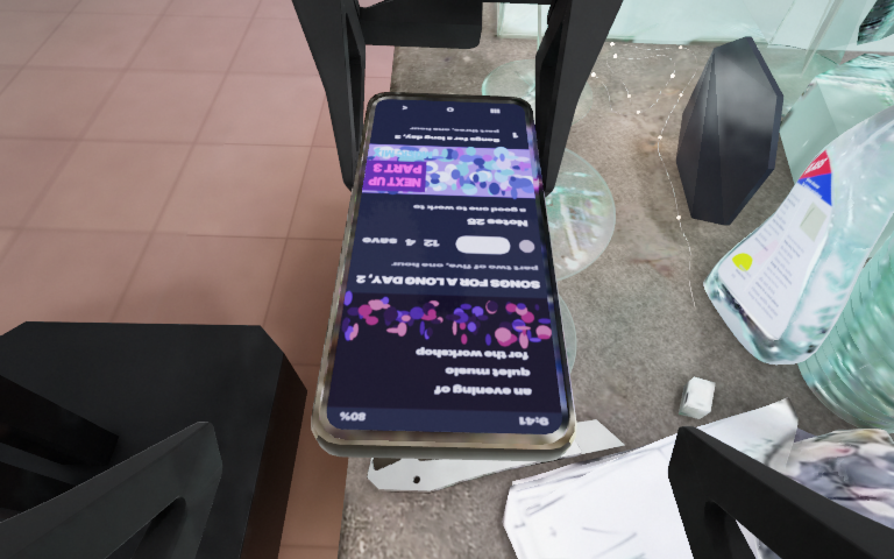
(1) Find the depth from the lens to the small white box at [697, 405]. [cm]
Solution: 35.0 cm
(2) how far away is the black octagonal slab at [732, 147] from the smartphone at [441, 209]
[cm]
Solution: 34.8 cm
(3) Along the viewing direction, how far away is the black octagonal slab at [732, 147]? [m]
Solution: 0.411 m
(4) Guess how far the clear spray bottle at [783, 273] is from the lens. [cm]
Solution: 35.0 cm
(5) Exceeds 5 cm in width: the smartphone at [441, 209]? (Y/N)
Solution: Y
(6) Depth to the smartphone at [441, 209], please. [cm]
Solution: 17.7 cm
